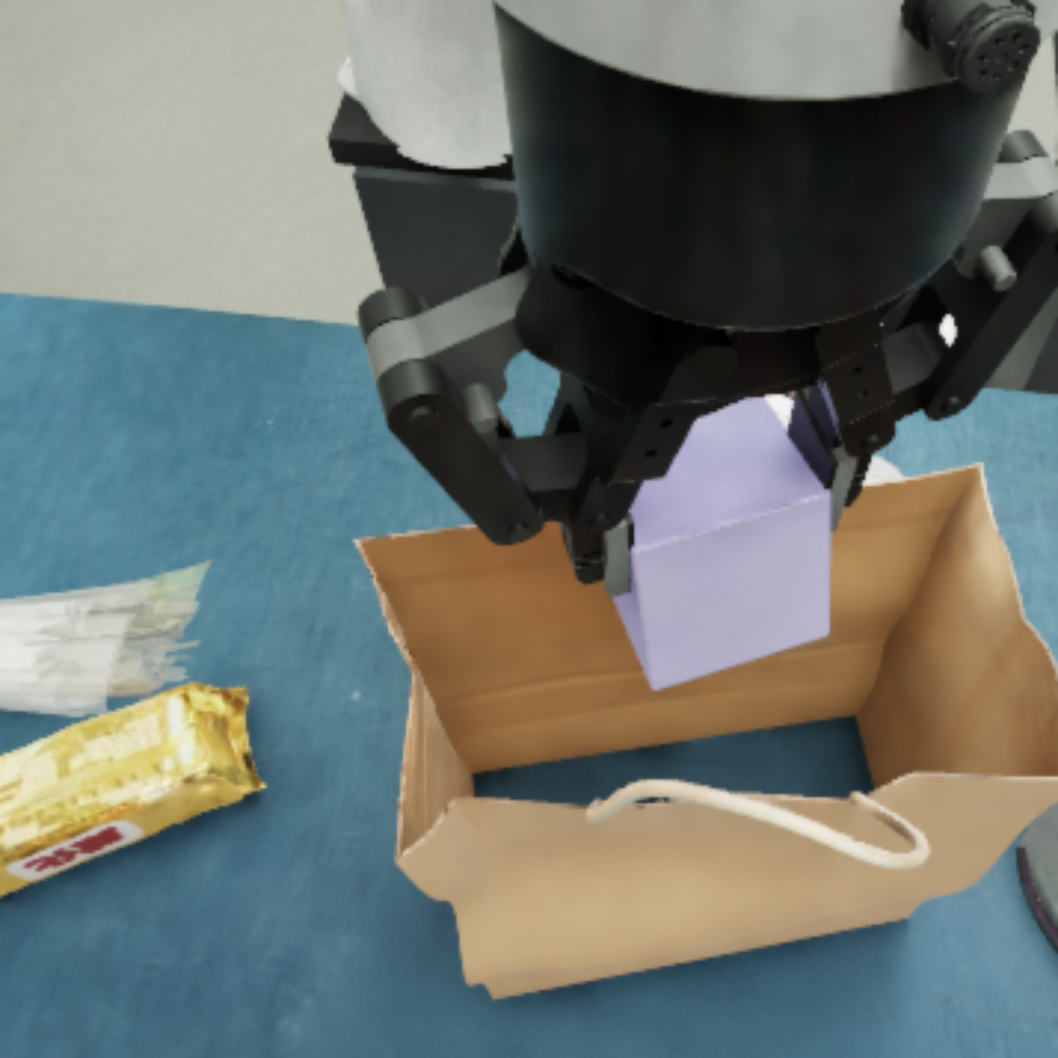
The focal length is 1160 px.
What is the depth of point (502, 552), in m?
0.392
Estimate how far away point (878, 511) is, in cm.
40.3
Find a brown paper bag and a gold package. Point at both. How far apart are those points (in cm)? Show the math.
Brown paper bag: at (985, 730), depth ≈ 42.1 cm
Gold package: at (51, 801), depth ≈ 53.1 cm
Difference across the image ≈ 39.9 cm
Depth difference = 53.1 − 42.1 = 11.0 cm
Straight-line distance = √(difference across the image² + depth difference²) = √(39.9² + 11.0²) = 41.4 cm
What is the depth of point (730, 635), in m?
0.293
